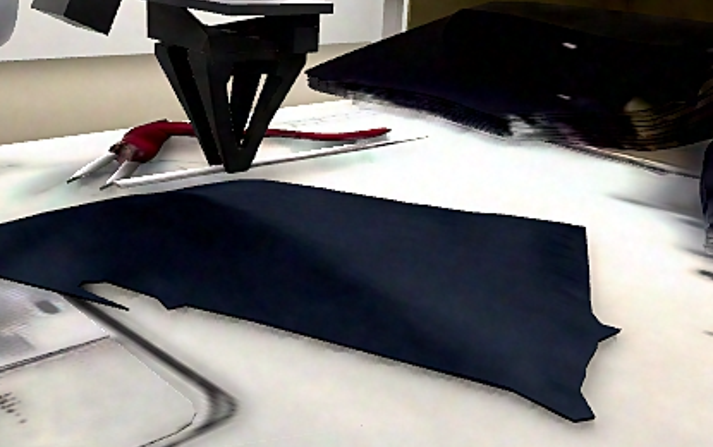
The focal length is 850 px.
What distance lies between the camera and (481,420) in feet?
0.893

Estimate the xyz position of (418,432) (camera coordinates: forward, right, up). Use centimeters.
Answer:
(26.4, 1.9, -6.3)

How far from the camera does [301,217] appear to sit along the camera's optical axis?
0.404 metres

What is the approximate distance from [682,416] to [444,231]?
0.148m

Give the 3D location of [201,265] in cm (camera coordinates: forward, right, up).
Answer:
(35.3, -6.4, -1.7)

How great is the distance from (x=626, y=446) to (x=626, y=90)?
0.425 meters

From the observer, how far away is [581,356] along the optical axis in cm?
30.7

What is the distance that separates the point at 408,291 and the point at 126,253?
0.122 meters

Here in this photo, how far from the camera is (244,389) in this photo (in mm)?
282

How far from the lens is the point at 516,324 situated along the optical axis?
0.319 metres

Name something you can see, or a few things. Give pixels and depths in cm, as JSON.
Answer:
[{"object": "thread snips", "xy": [145, 143], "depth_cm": 52.6}]

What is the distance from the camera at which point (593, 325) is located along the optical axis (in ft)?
1.088

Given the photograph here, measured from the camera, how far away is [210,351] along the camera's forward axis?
306 mm

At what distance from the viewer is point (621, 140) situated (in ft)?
2.059
